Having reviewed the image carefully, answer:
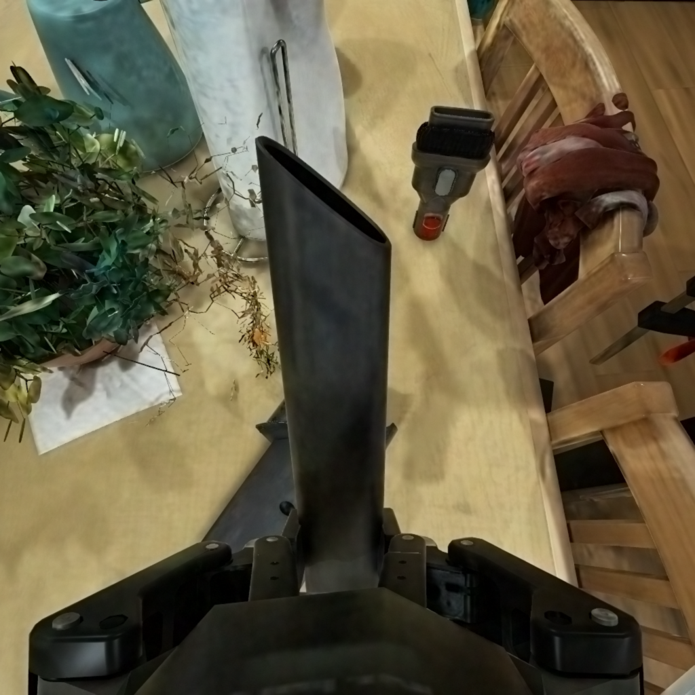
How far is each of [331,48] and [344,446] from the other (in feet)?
1.450

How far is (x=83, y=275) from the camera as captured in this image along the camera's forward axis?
0.249 m

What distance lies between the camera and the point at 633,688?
0.095m

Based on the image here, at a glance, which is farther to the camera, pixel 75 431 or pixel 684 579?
pixel 75 431

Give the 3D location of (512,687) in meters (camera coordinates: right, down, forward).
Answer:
(0.021, 0.043, 0.057)

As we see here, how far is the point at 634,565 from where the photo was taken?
1080mm

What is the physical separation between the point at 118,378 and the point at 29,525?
5.99 inches

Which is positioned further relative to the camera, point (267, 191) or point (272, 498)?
point (272, 498)

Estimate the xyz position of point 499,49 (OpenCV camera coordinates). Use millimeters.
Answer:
(218, -428, 645)

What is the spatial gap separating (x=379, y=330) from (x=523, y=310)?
426mm

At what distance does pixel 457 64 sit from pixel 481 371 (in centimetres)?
46.2

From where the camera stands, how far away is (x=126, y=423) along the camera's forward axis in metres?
0.449

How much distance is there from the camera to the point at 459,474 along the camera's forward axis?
1.432ft

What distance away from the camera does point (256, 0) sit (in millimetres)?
304

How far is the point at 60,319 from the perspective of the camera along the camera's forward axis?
30.3cm

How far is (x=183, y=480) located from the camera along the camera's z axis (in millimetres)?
430

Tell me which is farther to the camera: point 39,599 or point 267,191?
point 39,599
